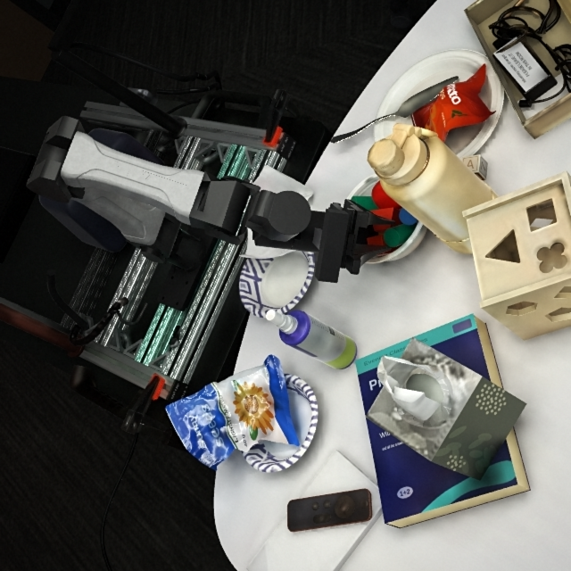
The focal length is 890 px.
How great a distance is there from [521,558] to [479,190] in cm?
47.6

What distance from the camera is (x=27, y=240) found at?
195.6 centimetres

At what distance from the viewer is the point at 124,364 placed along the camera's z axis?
159.2 cm

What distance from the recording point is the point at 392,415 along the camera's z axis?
42.06 inches

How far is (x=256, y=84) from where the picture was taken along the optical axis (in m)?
2.905

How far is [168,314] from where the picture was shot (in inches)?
61.47

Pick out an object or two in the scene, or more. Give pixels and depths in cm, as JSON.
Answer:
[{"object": "white rectangular slab", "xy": [280, 550], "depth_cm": 128.2}, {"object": "black power cable", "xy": [504, 36], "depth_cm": 135.3}]

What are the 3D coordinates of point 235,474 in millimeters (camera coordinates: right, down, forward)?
(-78, 297, 1397)

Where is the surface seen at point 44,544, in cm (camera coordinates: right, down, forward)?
(-74.7, 80.2, 274.8)

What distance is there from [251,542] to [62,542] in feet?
5.114

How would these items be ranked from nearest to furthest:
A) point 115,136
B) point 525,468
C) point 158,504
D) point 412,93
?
point 525,468
point 412,93
point 115,136
point 158,504

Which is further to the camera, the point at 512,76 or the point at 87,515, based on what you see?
the point at 87,515

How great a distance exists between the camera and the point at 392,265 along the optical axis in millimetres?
1357

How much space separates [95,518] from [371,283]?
1626mm

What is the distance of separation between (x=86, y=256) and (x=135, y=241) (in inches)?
15.98

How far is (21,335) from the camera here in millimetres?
1846

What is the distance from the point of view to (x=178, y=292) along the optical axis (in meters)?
1.556

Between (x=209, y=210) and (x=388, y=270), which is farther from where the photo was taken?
(x=388, y=270)
